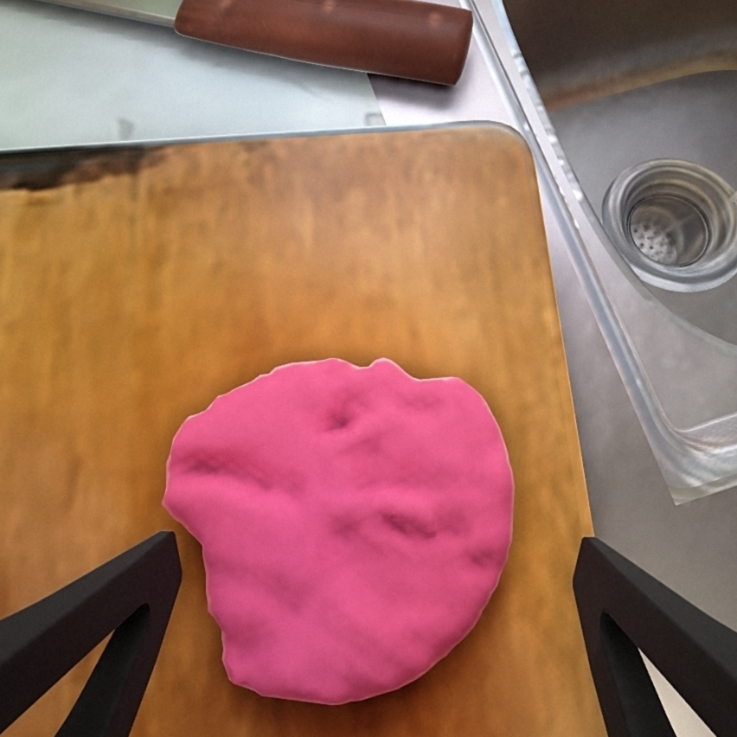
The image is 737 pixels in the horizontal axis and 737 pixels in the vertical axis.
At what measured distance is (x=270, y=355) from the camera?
0.15 metres

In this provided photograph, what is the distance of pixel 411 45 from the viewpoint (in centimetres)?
19.3

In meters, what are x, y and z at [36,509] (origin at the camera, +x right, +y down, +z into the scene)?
(-0.092, 0.039, 0.144)

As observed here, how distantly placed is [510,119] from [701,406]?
13.5 centimetres

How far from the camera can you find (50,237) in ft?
0.54

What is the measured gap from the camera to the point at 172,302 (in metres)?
0.16

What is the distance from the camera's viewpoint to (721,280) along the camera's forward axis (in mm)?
380

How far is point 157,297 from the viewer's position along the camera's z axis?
0.16 m

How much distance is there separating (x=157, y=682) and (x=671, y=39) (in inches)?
21.01

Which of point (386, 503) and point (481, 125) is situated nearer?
point (386, 503)

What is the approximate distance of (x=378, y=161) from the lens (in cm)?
16.8

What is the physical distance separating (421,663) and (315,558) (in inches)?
1.26

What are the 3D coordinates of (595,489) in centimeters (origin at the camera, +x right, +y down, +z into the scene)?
(7.5, 4.0, 16.7)

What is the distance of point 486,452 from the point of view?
0.12 meters

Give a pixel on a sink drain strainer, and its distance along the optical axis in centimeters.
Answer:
[674, 219], 42.7 centimeters

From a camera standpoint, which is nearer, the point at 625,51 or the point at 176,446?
the point at 176,446

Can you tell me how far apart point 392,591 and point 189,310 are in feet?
0.33

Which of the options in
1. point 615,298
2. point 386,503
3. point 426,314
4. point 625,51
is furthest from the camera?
point 625,51
